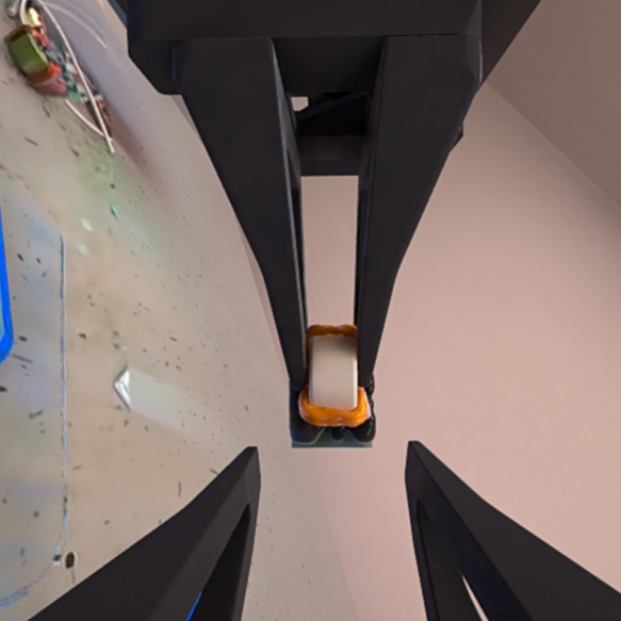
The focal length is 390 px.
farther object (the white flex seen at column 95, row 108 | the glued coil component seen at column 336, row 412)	the white flex
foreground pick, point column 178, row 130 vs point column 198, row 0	point column 198, row 0
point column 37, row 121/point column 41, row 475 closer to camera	point column 41, row 475
